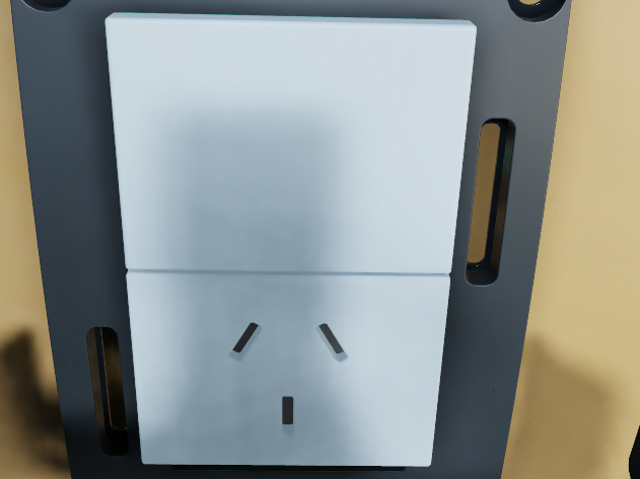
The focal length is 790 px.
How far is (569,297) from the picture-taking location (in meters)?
0.162

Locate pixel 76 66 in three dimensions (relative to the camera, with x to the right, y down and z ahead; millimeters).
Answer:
(-36, -26, 117)

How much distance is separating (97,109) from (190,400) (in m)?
0.050

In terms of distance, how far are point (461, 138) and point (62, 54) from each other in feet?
0.195

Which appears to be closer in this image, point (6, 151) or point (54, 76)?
point (54, 76)

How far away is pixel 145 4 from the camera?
11.4 cm

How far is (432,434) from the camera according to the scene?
13.7cm

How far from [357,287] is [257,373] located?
2.3cm

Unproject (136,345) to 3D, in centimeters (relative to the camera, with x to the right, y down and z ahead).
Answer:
(-3.0, 1.7, 12.8)

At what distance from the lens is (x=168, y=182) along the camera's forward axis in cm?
11.6

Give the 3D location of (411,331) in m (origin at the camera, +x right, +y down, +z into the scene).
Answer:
(0.015, 0.015, 0.128)

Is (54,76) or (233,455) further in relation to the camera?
(233,455)

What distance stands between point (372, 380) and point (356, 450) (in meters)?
0.015

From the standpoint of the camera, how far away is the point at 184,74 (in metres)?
0.110

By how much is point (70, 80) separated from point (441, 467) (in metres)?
0.095

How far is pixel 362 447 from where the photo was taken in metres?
0.137

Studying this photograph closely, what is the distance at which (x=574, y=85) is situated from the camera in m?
0.145

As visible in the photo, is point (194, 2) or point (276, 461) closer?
point (194, 2)

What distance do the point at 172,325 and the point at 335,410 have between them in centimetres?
3.1

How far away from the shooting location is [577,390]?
0.558 feet

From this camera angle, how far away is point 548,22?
116 millimetres
